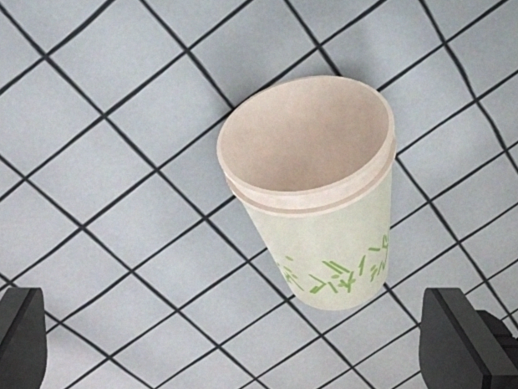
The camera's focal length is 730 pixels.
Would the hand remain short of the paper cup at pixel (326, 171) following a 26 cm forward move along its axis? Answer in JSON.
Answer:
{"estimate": false}
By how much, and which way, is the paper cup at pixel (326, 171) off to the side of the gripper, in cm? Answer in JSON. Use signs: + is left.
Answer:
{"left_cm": -4.9}
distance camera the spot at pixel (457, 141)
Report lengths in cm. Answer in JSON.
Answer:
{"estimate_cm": 36.5}
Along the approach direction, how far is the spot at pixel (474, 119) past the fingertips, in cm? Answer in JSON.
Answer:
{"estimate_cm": 19.6}
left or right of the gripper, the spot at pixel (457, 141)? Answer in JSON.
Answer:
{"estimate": "right"}
